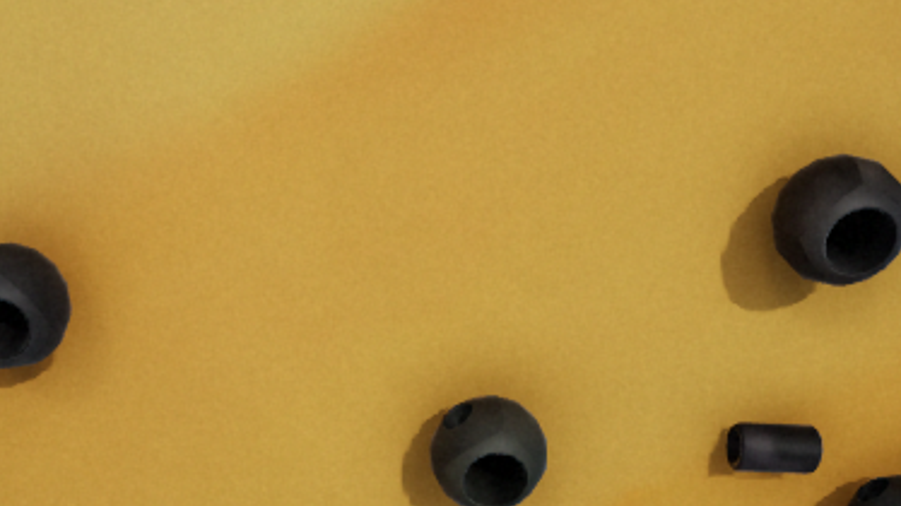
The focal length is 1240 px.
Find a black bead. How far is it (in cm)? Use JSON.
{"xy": [32, 312], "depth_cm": 16.8}
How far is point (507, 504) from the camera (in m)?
0.185
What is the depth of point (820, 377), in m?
0.194
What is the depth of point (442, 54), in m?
0.167
